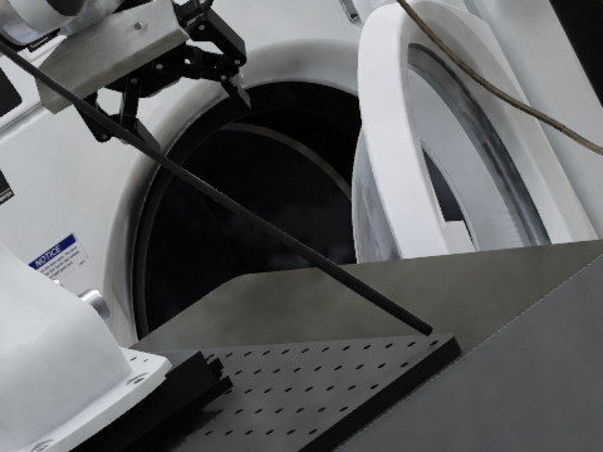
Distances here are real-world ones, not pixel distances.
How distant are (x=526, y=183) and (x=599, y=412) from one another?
1.664 meters

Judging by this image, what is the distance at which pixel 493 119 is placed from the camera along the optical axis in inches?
113.00

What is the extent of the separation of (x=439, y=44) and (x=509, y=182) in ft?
2.345

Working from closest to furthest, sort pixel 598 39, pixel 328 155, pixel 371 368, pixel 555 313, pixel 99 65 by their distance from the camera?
pixel 555 313 → pixel 598 39 → pixel 371 368 → pixel 99 65 → pixel 328 155

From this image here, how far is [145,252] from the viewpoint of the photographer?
8.983 feet

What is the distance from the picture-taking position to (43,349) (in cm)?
180.9

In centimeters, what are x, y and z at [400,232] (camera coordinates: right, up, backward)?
(8.4, -0.6, -246.4)

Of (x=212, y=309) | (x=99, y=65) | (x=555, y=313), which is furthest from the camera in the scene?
(x=99, y=65)

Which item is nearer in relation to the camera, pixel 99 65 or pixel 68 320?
pixel 68 320

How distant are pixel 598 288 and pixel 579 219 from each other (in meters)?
1.535

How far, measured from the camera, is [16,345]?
1.809 metres

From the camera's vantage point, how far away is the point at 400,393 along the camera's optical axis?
1.728 metres

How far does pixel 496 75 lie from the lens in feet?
9.443

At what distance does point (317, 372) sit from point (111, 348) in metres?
0.132

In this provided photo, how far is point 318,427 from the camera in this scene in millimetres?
1713

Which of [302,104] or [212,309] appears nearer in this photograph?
[212,309]

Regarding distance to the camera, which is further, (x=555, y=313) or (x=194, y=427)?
(x=194, y=427)

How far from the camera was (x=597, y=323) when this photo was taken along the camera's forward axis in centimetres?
135.8

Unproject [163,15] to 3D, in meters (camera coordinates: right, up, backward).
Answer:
(-0.110, 0.168, -2.312)

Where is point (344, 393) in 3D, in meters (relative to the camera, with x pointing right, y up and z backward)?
(0.026, -0.102, -1.751)

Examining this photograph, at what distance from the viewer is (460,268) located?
6.365 feet

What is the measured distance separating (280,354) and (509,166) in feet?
3.328

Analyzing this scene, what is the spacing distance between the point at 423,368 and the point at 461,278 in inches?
7.38
